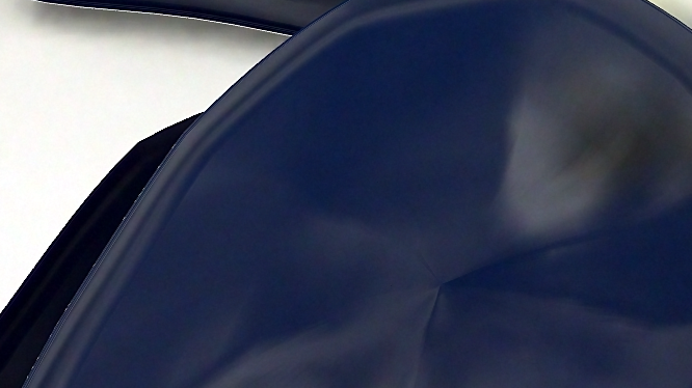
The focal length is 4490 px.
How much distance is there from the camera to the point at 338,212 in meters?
2.44

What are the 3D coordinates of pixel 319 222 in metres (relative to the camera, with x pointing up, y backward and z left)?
(-0.016, -2.439, 0.014)

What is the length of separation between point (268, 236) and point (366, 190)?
0.06 meters

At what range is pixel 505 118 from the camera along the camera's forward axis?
8.110 feet

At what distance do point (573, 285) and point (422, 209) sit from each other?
0.11 metres

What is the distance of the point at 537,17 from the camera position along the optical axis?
8.294ft

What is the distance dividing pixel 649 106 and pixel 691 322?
19.1 centimetres

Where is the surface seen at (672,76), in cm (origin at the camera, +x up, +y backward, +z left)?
(6.5, -248.4, -18.1)

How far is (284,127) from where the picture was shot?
2504 millimetres

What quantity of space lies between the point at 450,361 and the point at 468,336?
0.057ft

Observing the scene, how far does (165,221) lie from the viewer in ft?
8.14

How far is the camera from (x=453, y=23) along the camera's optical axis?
8.321ft

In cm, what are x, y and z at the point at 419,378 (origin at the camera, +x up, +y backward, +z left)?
(-9.7, -235.2, -3.8)

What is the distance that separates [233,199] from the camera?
2474 millimetres

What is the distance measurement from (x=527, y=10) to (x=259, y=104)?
160 mm

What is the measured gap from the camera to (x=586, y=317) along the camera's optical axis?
7.696 feet

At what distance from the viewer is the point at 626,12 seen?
8.277 feet

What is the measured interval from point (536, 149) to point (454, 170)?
47 millimetres
